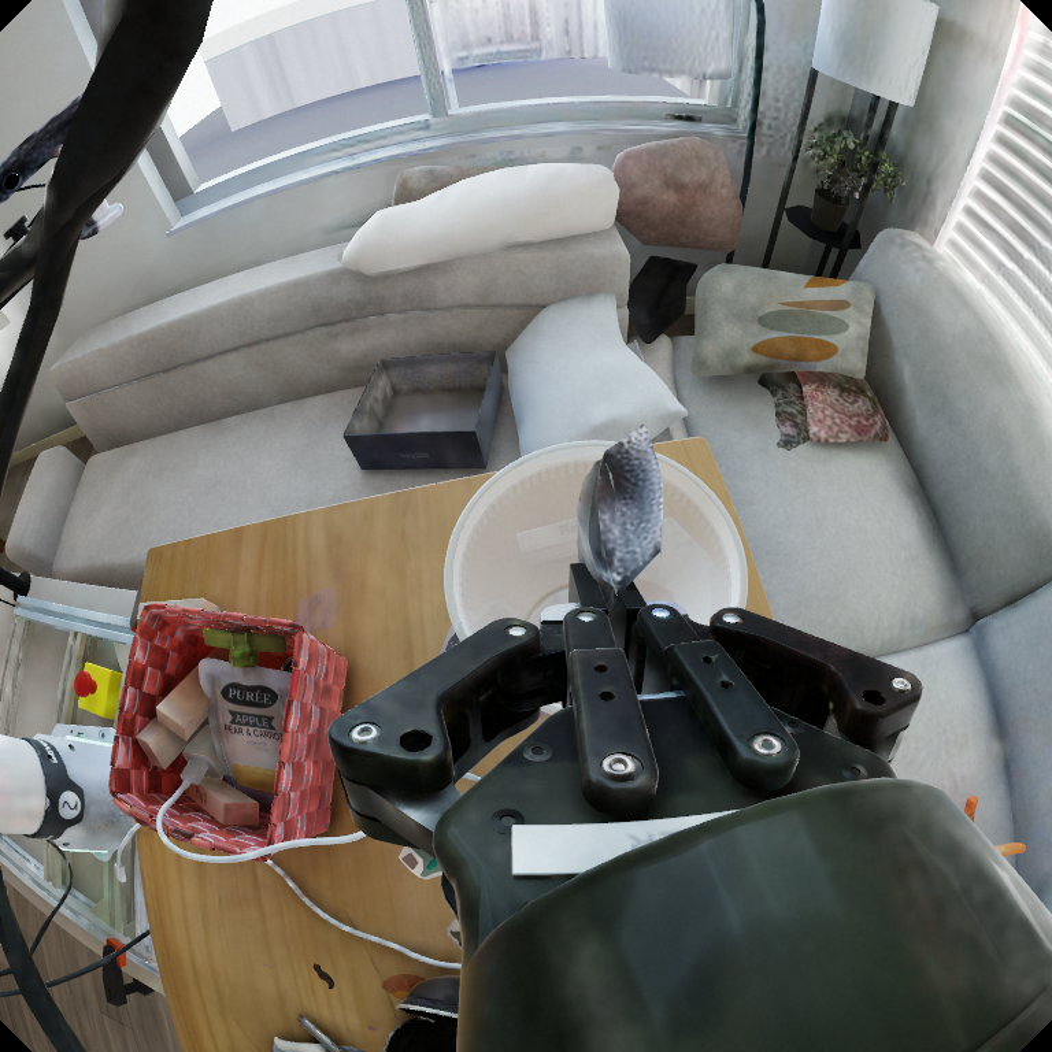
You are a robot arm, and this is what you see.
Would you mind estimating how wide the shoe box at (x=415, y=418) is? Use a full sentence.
From the image, the width of the shoe box at (x=415, y=418) is estimated at 33.7 cm.
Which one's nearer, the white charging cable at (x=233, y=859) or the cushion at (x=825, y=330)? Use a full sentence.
Between the white charging cable at (x=233, y=859) and the cushion at (x=825, y=330), the one closer to the camera is the white charging cable.
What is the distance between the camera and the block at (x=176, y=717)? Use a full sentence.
In camera coordinates, the block at (x=176, y=717) has a depth of 23.4 cm.
